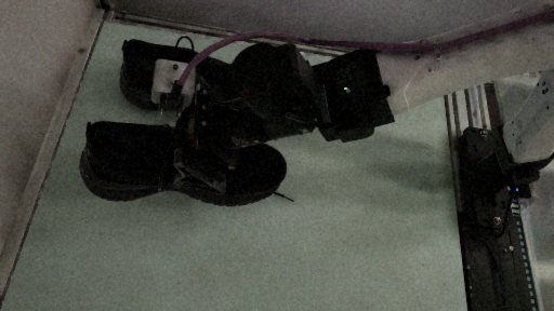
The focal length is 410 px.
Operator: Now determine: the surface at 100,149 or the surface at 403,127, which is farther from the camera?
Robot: The surface at 403,127
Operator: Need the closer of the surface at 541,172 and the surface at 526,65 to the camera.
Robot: The surface at 526,65
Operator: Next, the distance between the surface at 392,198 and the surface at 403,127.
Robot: About 15.3 centimeters
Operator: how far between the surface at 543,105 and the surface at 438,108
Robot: About 34.6 centimeters
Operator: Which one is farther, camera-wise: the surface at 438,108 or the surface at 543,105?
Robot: The surface at 438,108
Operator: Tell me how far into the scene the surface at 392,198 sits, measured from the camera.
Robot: About 73.7 centimeters
